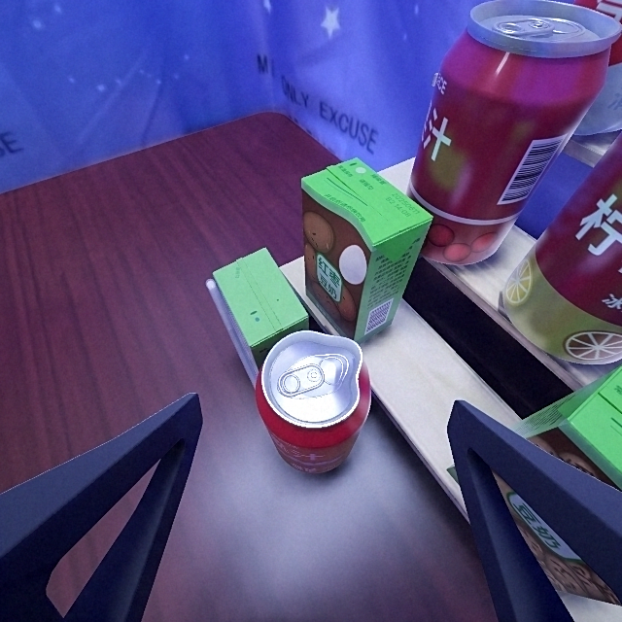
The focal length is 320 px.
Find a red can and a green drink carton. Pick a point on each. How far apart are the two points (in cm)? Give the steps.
Red can: at (297, 397), depth ≈ 16.2 cm
Green drink carton: at (346, 235), depth ≈ 17.2 cm
Gap in the image plane ≈ 8.8 cm
Depth gap = 17.2 - 16.2 = 1.0 cm
Straight-line distance = √(gap in the image plane² + depth gap²) = √(8.8² + 1.0²) = 8.9 cm
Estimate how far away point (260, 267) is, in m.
0.218
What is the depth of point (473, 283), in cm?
19.9
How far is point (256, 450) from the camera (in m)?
0.253
